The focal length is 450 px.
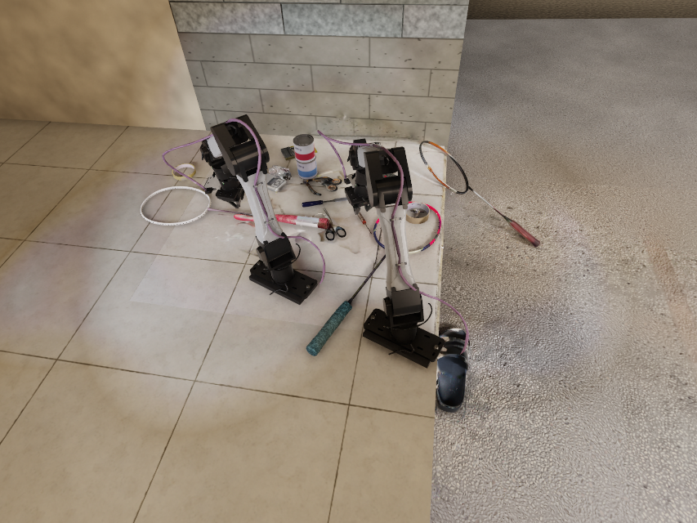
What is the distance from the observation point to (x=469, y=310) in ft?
5.415

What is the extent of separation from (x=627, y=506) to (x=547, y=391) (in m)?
0.341

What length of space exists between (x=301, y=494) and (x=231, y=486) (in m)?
0.150

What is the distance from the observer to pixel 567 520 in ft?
3.830

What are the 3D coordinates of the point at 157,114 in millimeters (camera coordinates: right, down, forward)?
(-806, -618, 1891)

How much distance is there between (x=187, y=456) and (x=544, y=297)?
1.303 m

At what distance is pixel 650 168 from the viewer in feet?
7.238

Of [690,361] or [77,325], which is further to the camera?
[690,361]

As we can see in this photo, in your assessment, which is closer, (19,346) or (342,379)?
(342,379)

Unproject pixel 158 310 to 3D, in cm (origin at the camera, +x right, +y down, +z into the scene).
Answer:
(-53.8, 14.0, 126.8)

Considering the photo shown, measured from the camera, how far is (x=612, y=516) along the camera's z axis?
46.04 inches

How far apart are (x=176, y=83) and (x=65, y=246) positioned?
762 mm

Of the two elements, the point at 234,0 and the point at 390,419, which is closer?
the point at 390,419

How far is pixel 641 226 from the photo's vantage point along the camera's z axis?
1.920m

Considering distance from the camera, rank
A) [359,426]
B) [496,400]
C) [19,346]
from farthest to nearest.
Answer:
1. [496,400]
2. [19,346]
3. [359,426]

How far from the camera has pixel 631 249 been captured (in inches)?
72.00

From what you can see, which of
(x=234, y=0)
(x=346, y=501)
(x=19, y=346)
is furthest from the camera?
(x=234, y=0)

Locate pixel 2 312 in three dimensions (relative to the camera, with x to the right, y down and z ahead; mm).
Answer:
(-997, 147, 1281)

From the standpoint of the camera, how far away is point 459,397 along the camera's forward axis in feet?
4.525

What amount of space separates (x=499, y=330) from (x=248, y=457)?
966mm

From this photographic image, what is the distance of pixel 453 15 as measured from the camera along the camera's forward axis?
4.676ft

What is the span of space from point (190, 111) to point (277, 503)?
5.030 ft

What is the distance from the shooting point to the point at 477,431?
133.5 cm
